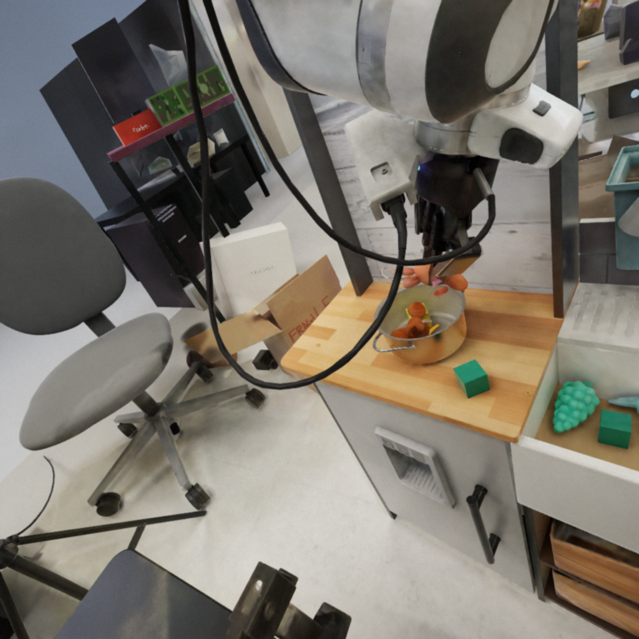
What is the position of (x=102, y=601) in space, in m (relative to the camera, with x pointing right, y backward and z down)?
(-0.171, -0.300, 0.223)

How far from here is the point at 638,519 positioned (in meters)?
0.39

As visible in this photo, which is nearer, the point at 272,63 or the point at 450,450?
the point at 272,63

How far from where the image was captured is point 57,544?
1334 mm

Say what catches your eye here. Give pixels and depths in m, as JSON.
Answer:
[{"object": "green cube block", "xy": [469, 384], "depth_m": 0.459}, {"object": "orange brown toy", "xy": [416, 309], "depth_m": 0.558}, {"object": "chair", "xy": [76, 287], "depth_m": 1.306}]

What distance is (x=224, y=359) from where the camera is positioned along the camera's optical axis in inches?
66.81

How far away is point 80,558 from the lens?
1250mm

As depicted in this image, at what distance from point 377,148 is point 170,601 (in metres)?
0.40

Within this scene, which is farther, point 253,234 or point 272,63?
point 253,234

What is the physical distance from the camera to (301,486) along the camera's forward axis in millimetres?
1138

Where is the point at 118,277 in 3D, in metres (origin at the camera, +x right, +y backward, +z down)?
(-0.714, -1.354, -0.150)

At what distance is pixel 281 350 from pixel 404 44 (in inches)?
47.98

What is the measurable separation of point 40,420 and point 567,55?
1.35 m

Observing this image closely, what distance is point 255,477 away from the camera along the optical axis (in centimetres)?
122.7

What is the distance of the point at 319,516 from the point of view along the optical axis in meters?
1.04

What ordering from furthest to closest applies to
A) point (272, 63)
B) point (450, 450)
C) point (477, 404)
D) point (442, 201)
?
point (450, 450), point (477, 404), point (442, 201), point (272, 63)

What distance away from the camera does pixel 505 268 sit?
56.9 cm

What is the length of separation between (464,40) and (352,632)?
102.6 cm
